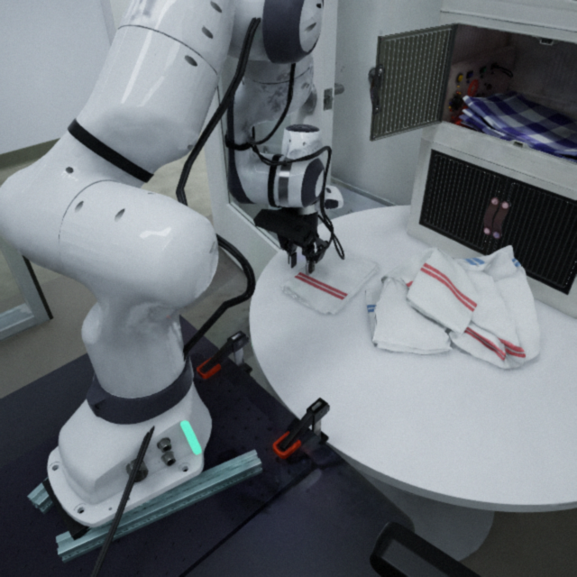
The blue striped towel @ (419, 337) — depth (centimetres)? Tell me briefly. The blue striped towel @ (419, 337) is at a depth of 100.9 cm.
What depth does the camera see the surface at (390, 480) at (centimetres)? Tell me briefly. From where the picture was taken, the surface at (390, 480) is about 79.9 cm away.
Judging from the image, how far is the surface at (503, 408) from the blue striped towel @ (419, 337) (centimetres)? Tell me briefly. Straight-line distance, the surface at (503, 408) to the blue striped towel @ (419, 337): 20.4 cm.
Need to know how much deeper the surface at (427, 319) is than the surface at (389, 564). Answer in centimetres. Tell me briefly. The surface at (427, 319) sits deeper in the scene than the surface at (389, 564), by 65.5 cm.
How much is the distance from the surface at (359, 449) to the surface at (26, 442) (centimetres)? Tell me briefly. The real-world distance between the surface at (359, 449) and the surface at (26, 442) is approximately 53.3 cm.
